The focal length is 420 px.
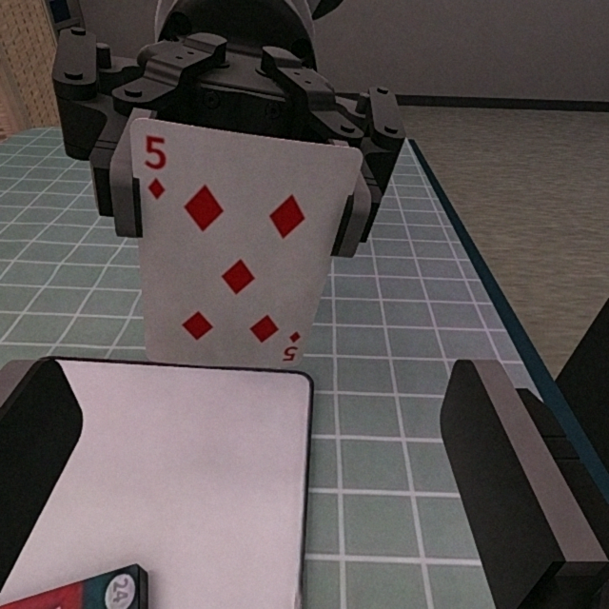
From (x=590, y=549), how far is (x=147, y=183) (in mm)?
107

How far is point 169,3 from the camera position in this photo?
0.707 feet

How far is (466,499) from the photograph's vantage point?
0.08 m

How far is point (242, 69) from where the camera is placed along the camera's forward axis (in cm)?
17.2

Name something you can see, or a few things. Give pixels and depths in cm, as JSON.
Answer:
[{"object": "playing card", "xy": [245, 273], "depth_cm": 12.5}]

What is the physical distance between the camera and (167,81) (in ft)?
0.46

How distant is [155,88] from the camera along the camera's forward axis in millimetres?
135

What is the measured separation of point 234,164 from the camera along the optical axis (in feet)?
0.33

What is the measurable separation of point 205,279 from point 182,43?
0.401 feet

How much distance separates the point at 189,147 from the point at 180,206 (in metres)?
0.02

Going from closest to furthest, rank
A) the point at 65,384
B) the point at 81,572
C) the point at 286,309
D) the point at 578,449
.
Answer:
1. the point at 65,384
2. the point at 286,309
3. the point at 81,572
4. the point at 578,449

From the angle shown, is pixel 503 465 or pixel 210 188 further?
pixel 210 188

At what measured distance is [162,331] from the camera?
0.14m

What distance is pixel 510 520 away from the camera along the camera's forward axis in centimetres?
6.0

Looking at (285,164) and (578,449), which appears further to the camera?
(578,449)

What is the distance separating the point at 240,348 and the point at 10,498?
0.09 m

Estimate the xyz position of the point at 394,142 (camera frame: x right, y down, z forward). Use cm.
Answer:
(3.2, -5.8, 14.9)

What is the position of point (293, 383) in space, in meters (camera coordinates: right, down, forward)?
(-0.008, 0.061, 0.325)
